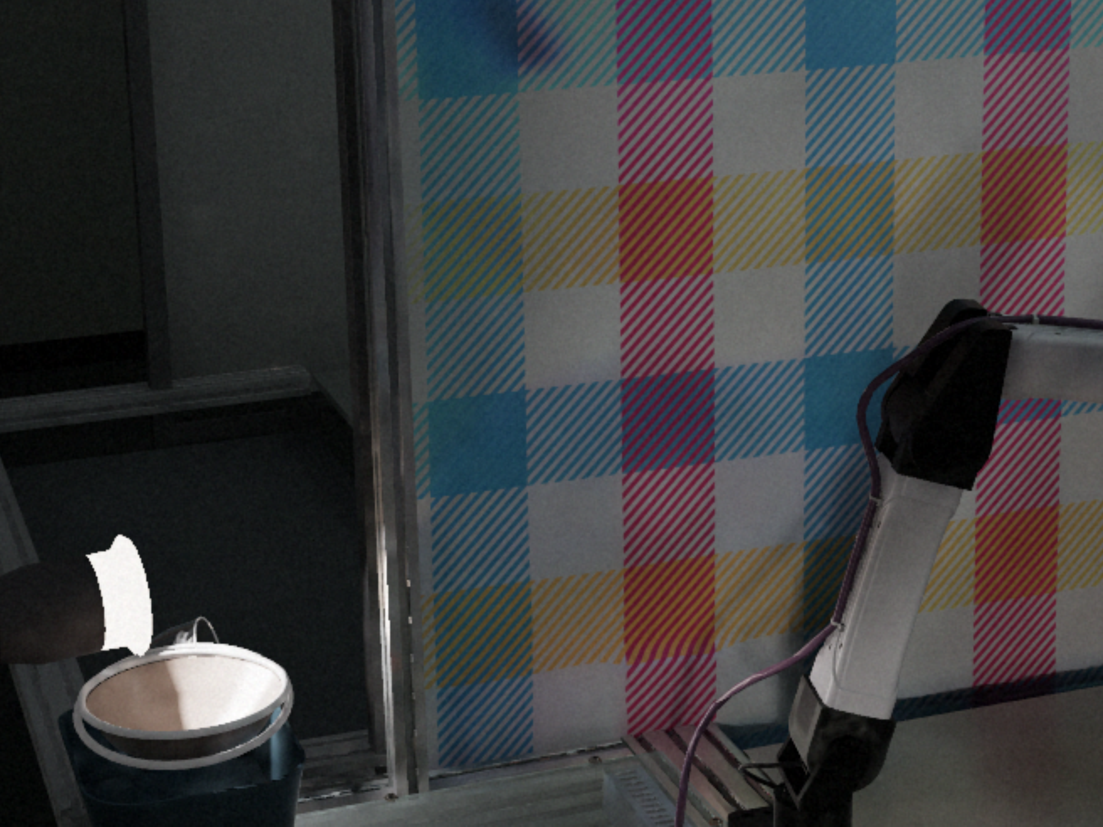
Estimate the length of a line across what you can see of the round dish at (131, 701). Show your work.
Physical size ≈ 17.9 cm
Edge pixels: (74, 706), (292, 706)
Size in pixels = 292 - 74 = 218 px
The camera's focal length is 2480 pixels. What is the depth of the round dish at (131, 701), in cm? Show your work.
Depth = focal length · physical size / size in pixels = 2480 · 17.9 / 218 = 203.6 cm
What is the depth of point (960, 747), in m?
2.213
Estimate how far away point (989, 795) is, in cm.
211.9
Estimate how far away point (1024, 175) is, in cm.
226.3
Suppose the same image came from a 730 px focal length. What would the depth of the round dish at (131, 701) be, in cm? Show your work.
Depth = focal length · physical size / size in pixels = 730 · 17.9 / 218 = 59.9 cm
